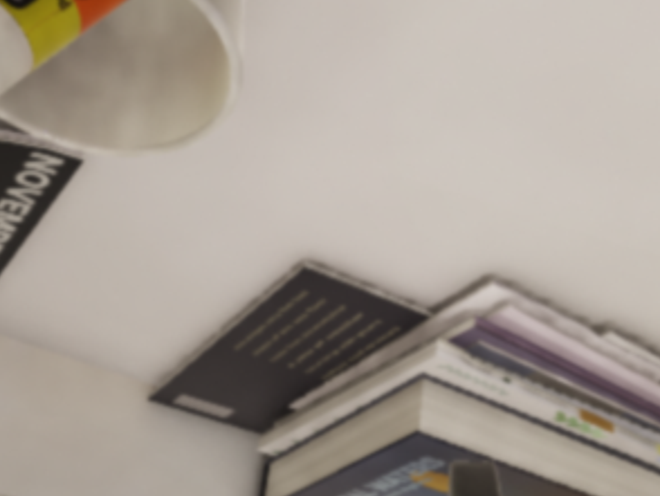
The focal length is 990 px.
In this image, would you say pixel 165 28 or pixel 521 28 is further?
pixel 521 28

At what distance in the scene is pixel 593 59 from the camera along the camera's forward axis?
0.414 metres

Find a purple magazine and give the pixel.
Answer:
(481, 326)

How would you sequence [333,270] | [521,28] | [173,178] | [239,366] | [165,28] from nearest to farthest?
[165,28] → [521,28] → [173,178] → [333,270] → [239,366]

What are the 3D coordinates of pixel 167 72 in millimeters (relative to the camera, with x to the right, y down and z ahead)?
(-58, -63, 362)

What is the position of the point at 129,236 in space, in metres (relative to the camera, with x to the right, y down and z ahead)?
(-0.110, -0.006, 0.553)

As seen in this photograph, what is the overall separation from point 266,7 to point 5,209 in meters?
0.205

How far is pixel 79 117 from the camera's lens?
0.353 meters

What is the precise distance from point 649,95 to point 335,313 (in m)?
0.234

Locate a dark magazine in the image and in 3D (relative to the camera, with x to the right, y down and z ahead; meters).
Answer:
(355,322), at (0.016, 0.044, 0.591)

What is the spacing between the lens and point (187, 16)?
0.372 metres

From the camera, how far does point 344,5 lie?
1.323 ft

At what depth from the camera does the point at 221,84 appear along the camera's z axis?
334 millimetres

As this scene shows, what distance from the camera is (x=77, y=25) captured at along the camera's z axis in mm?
316

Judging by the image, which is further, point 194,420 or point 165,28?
point 194,420

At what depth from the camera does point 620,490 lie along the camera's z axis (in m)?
0.618

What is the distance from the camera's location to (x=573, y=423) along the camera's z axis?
1.970 feet

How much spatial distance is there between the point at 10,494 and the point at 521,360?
32.1 cm

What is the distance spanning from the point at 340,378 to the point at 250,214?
16.7cm
